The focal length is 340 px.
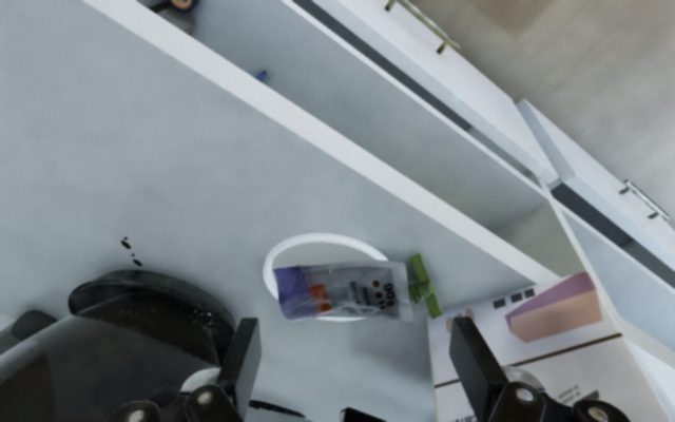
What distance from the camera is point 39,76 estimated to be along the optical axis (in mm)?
208

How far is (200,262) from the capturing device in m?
0.31

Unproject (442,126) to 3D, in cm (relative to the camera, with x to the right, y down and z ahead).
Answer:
(12.6, -10.2, 41.4)

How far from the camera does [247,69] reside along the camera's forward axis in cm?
39.5

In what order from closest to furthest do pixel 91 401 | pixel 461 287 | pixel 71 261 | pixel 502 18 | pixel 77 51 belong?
pixel 77 51, pixel 91 401, pixel 461 287, pixel 71 261, pixel 502 18

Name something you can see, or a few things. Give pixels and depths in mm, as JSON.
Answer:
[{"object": "food sachet", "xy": [347, 299], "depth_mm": 291}]

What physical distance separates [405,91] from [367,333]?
27.4 cm

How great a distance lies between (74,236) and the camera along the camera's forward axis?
1.015 feet

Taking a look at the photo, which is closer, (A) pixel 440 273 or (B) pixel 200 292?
(A) pixel 440 273

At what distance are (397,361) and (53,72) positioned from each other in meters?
0.40

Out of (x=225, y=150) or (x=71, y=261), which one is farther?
(x=71, y=261)

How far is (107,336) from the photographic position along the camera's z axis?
0.904ft

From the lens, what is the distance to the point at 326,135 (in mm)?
233

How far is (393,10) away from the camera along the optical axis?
514mm

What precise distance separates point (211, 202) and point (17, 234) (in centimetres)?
20.8

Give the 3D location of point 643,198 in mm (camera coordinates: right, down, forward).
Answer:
(556, -22, 625)

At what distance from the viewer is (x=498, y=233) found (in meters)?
0.51

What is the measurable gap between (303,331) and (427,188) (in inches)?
9.91
